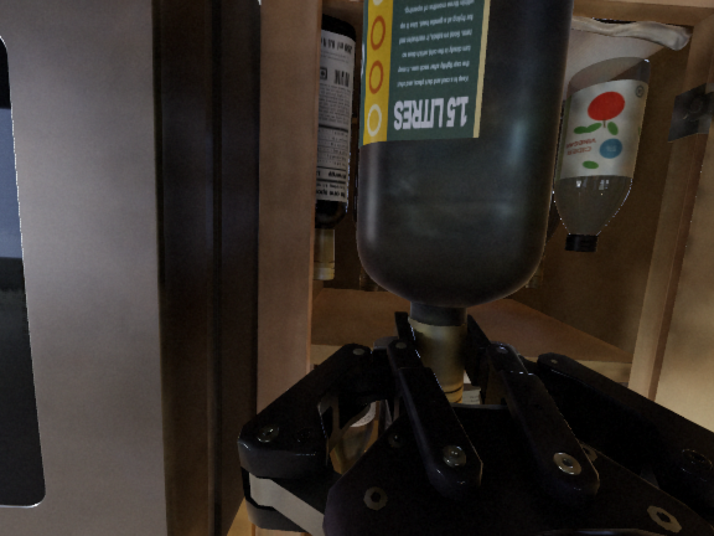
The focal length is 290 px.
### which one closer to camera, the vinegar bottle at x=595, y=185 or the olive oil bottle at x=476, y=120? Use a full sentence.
Measured from the camera, the closer of the vinegar bottle at x=595, y=185 and the olive oil bottle at x=476, y=120 is the olive oil bottle.

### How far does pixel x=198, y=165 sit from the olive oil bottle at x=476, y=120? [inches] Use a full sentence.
From the olive oil bottle at x=476, y=120 to pixel x=198, y=165 it is 6 inches.

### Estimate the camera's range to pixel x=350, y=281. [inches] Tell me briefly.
The camera is separated from pixel x=350, y=281 by 21 inches.

